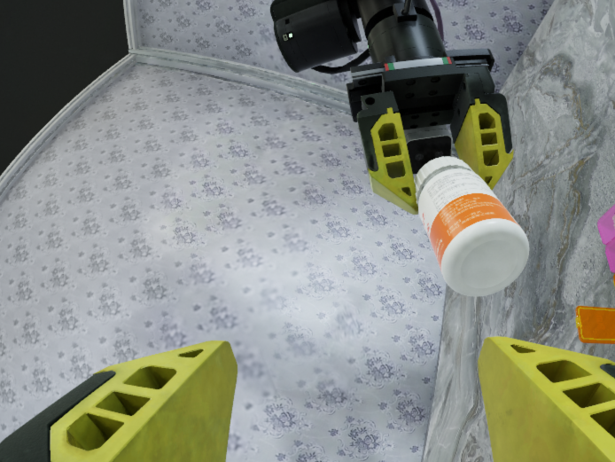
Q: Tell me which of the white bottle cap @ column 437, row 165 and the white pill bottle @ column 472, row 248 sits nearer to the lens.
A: The white pill bottle
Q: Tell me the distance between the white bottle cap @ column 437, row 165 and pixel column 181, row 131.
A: 69.2 cm
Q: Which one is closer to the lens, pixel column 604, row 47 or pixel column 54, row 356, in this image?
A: Pixel column 604, row 47
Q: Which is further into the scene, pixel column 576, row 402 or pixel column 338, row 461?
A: Pixel column 338, row 461
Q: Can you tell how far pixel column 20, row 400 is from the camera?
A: 37.5 cm
